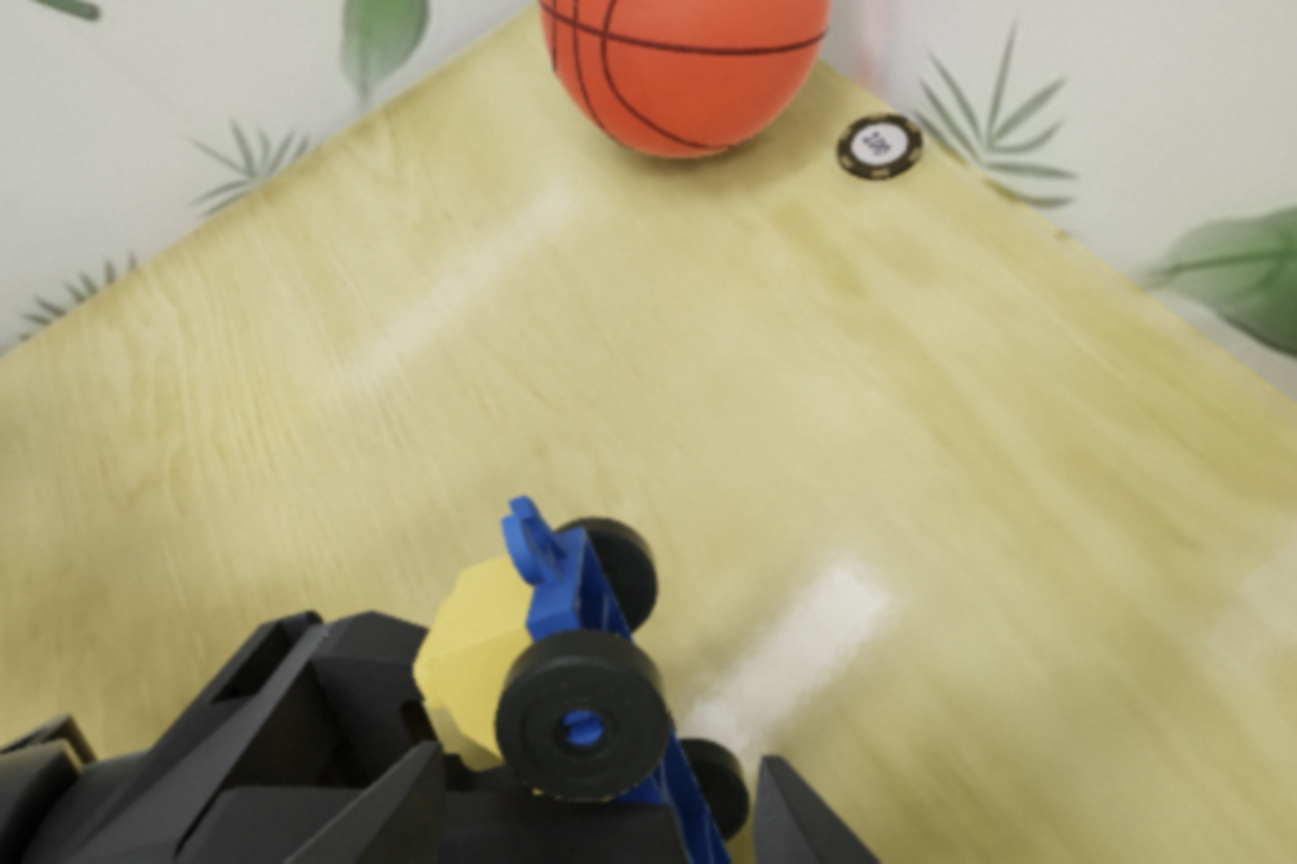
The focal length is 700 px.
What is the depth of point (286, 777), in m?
0.139
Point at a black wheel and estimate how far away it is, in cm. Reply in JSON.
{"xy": [542, 699], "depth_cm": 10.8}
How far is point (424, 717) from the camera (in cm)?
17.0
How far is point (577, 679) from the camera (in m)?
0.106
